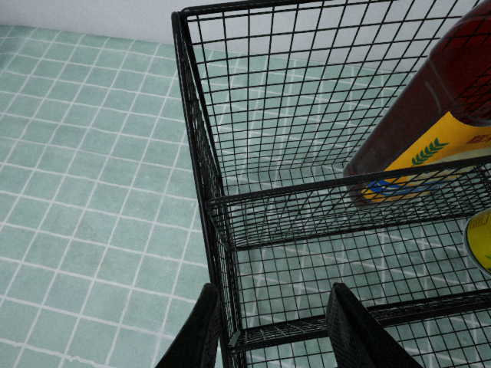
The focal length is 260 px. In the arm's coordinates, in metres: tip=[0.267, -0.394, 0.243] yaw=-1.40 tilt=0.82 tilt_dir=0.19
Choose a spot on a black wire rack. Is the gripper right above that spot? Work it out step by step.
Black wire rack: at (226, 346)
Where the gripper would land: (258, 296)
Offset right in the image ≈ -0.022 m
Offset up in the image ≈ -0.025 m
Image right, in the arm's axes = (cos(yaw), sin(yaw)) = (cos(-1.40), sin(-1.40)) = (0.170, -0.985)
Image up, in the arm's axes = (-sin(yaw), cos(yaw)) = (0.985, 0.170)
Move = offset right × image right + offset up × image up = -0.022 × (0.170, -0.985) + (-0.025) × (0.985, 0.170) = (-0.028, 0.017) m
New position = tip + move = (0.267, -0.394) + (-0.028, 0.017) = (0.239, -0.377) m
Length of the move = √((-0.028)² + 0.017²) = 0.033 m
Lined up (within 0.02 m)? 0.033 ≥ 0.02, so no
